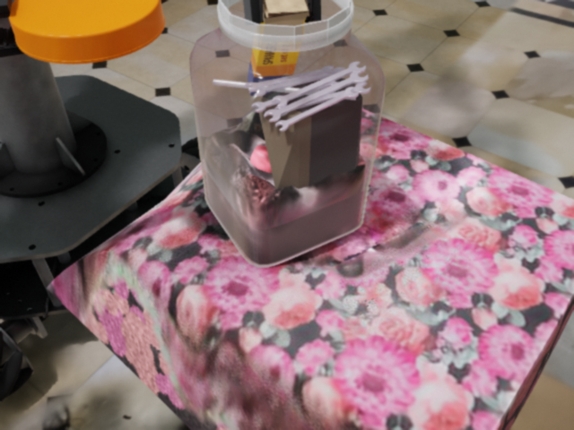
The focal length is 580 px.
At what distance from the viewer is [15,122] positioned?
3.361 feet

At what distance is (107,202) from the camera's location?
1.062 meters

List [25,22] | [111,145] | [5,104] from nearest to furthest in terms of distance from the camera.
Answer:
[25,22]
[5,104]
[111,145]

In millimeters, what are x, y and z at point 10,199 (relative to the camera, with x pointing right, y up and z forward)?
(-515, 29, 1071)

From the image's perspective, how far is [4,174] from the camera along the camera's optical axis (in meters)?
1.097

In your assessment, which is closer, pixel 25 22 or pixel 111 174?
pixel 25 22

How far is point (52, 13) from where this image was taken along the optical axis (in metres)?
0.423

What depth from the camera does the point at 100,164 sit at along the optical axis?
1136 mm

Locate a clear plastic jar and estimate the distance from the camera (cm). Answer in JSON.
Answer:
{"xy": [272, 98], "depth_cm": 43.5}

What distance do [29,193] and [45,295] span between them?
0.652ft

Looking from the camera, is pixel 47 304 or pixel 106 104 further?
pixel 106 104

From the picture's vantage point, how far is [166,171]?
1.124 metres

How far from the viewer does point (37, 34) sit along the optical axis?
402 mm

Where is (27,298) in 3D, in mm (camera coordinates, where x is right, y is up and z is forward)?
(-498, -161, 1103)

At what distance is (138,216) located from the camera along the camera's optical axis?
1.260 meters

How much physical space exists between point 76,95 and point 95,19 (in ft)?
3.194

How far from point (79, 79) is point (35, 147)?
1.177 feet

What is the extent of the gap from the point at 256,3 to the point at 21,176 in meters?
0.822
